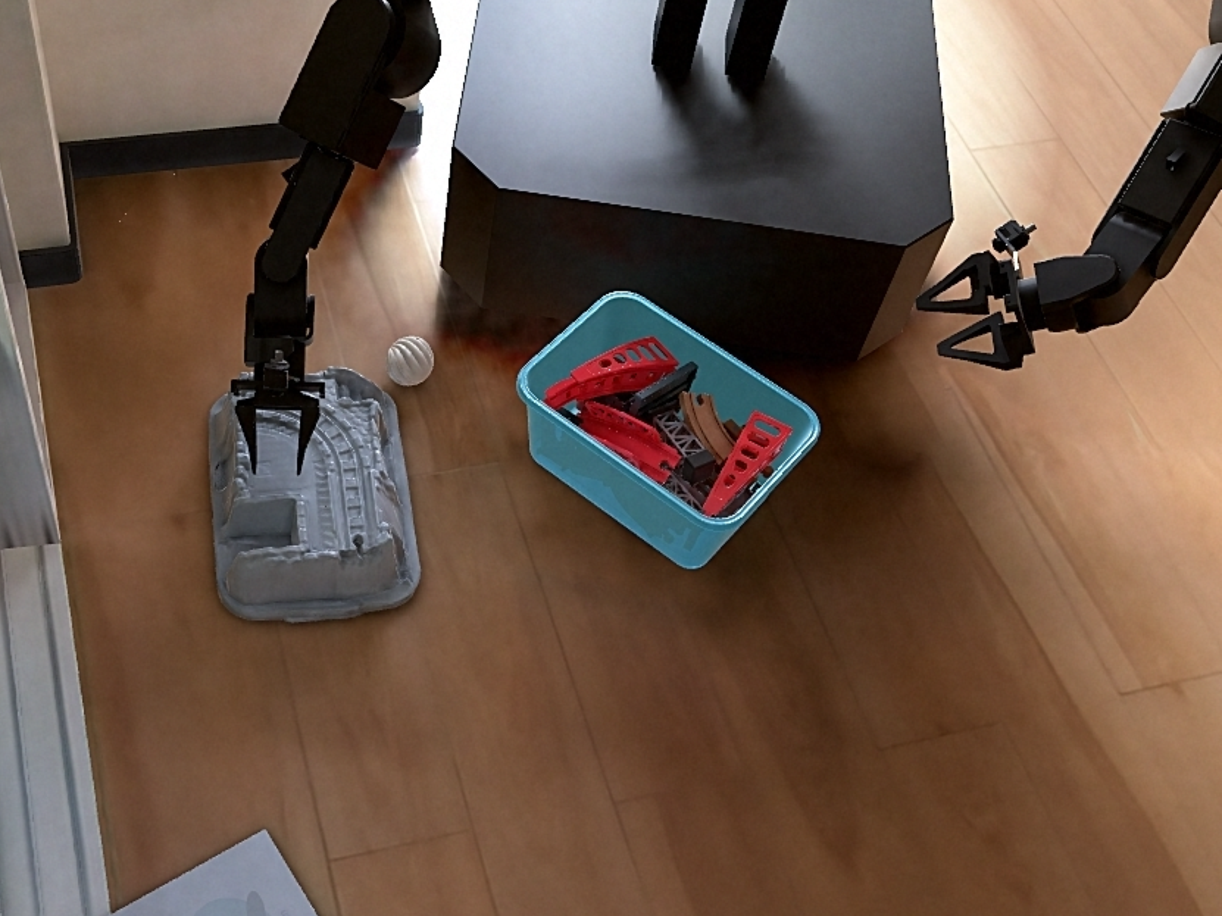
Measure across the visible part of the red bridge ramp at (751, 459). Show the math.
Physical size ≈ 11.0 cm
Endpoints: (728, 502), (773, 419)
Apparent size = √((773 - 728)² + (502 - 419)²) = 94 px
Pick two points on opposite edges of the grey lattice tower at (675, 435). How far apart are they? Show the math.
Physical size ≈ 10.2 cm
Endpoints: (658, 407), (704, 479)
Apparent size = √((704 - 658)² + (479 - 407)²) = 85 px
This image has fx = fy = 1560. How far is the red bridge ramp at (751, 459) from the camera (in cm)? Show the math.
Depth = focal length × physical size / apparent size = 1560 × 11.0 / 94 = 182.6 cm
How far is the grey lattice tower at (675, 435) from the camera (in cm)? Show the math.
Depth = focal length × physical size / apparent size = 1560 × 10.2 / 85 = 187.2 cm
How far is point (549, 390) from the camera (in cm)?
180.6
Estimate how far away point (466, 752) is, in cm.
166.5
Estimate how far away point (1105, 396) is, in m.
2.04
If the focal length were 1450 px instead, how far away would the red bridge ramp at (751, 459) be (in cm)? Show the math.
Depth = focal length × physical size / apparent size = 1450 × 11.0 / 94 = 169.7 cm
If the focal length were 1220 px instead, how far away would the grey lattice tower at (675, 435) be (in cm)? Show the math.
Depth = focal length × physical size / apparent size = 1220 × 10.2 / 85 = 146.4 cm
